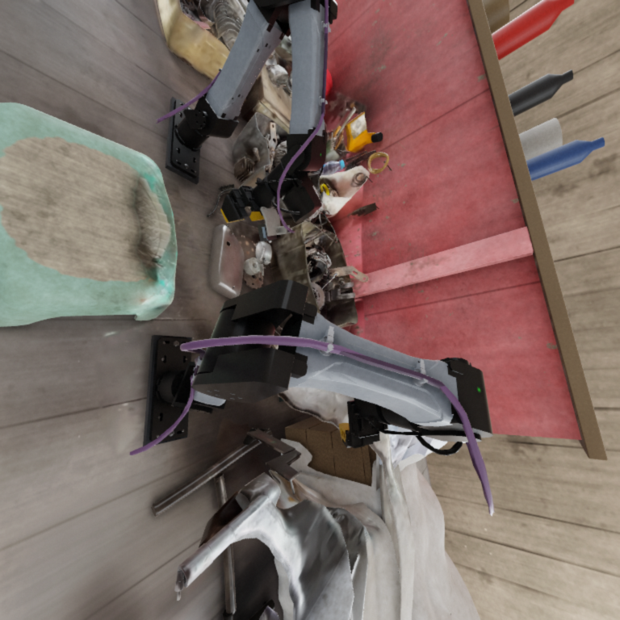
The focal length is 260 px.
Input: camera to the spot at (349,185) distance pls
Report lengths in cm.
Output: approx. 107 cm
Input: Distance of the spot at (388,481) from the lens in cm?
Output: approx. 53 cm
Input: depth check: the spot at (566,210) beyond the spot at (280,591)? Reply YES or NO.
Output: YES
